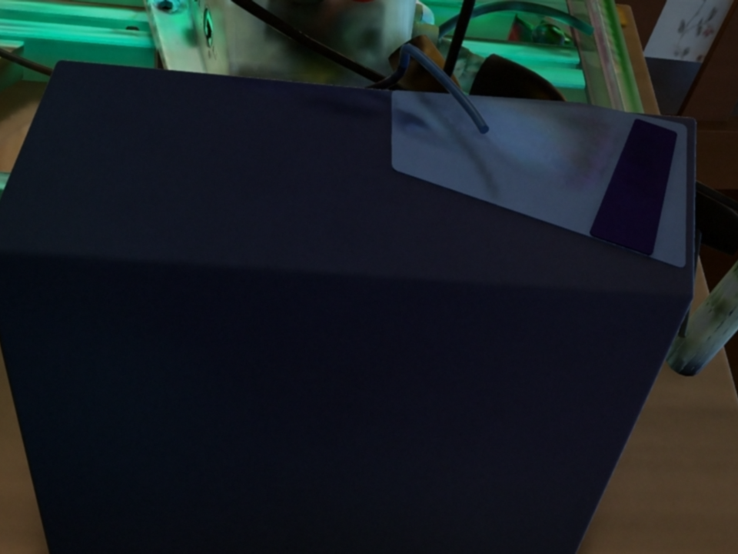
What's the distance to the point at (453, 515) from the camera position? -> 75.7 cm
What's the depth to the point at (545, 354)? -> 66.1 cm
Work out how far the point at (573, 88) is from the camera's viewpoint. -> 98.6 cm
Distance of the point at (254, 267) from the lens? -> 60.1 cm
